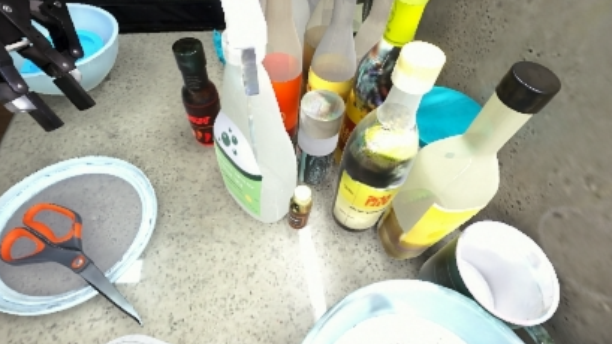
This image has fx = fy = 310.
How far is the dark green mug @ <522, 301> from me, looking through this camera? [mm] Format: JSON Answer: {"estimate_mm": 309}
What's farther from the viewpoint: the lid @ <130, 217> or the light blue bowl @ <490, 338>? Format: JSON Answer: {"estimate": "lid"}
i need the depth for the surface at <303, 299>
[mm] Format: JSON Answer: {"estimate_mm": 352}
how far away is the clear spray bottle @ <243, 160> from the lid @ <130, 217>
[mm] Format: JSON Answer: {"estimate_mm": 189}
As seen in the photo, which lies farther from the camera: the clear spray bottle @ <243, 160> or the soy sauce bottle @ <386, 148>? Format: JSON Answer: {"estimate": "clear spray bottle"}
